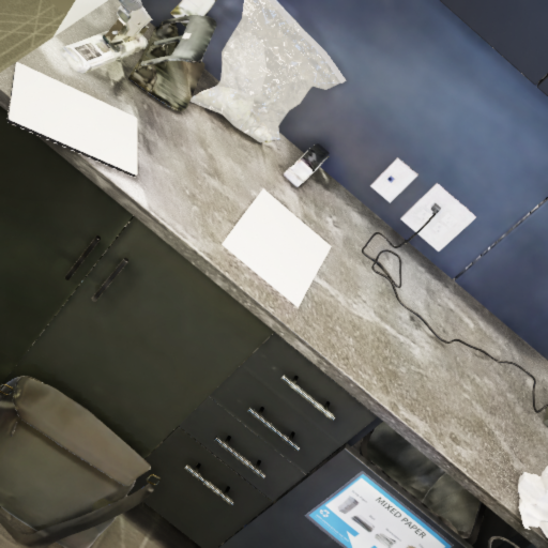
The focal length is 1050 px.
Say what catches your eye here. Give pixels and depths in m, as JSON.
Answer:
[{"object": "drawer", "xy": [250, 405], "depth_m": 2.465}, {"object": "dark bag", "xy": [90, 472], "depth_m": 2.588}, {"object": "black cable", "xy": [377, 262], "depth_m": 2.646}, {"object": "crumpled plastic bag", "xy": [269, 55], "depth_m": 2.574}, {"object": "white board", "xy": [106, 125], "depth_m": 2.331}]

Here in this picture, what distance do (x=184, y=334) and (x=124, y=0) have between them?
0.762 metres

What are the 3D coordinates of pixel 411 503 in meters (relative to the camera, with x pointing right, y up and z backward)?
(0.323, -0.540, -2.459)

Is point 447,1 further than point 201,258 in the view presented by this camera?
No

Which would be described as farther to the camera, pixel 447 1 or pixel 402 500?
pixel 402 500

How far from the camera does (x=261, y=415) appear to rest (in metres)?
2.471

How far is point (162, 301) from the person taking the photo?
2385 mm

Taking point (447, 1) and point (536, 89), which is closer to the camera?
point (447, 1)

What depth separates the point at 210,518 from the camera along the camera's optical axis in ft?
8.887

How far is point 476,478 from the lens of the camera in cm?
235.8

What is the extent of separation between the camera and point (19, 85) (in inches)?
88.24

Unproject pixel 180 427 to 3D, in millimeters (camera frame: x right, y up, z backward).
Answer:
(-231, -378, -2577)

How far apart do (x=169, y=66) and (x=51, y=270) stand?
604 mm

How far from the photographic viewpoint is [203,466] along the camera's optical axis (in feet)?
8.589

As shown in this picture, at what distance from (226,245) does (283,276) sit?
154mm

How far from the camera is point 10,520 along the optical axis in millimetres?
2603

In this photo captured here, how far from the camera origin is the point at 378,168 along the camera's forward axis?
8.961ft

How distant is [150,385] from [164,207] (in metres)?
0.486
